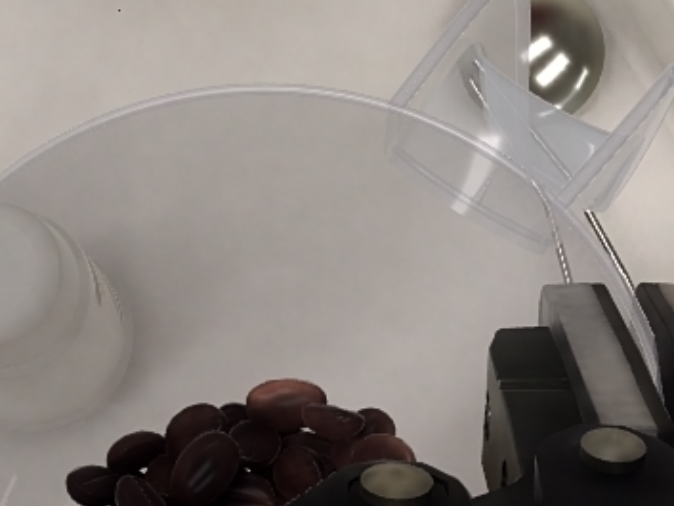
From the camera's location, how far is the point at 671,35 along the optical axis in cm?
37.5

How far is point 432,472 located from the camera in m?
0.124

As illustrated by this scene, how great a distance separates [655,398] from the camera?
14.1 centimetres

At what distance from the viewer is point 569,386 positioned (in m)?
0.151

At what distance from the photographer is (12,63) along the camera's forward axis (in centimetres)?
38.1

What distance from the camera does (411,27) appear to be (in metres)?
0.387

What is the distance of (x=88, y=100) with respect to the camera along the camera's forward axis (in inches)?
14.93

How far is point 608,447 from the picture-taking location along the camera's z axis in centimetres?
12.4
